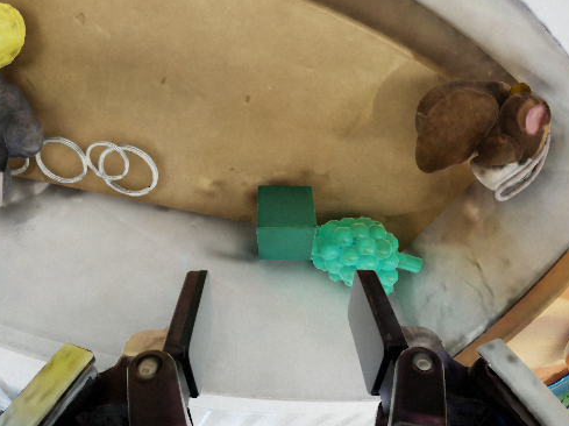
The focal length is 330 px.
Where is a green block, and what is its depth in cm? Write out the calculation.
Location: (293, 234)
Endpoints: (286, 185), (286, 259)
Size in the image = 259 − 185 = 74 px
Actual size ≈ 4.0 cm
Distance from the camera = focal length × actual size ÷ size in the image = 330 × 4.0 ÷ 74 = 17.8 cm
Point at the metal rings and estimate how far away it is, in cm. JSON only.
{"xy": [154, 183], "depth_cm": 16.5}
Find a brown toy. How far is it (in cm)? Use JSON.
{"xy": [499, 129], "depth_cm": 10.0}
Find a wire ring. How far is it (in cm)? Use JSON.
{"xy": [45, 141], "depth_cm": 13.7}
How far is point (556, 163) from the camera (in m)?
0.106
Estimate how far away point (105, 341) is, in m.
0.116
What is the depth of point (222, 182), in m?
0.175
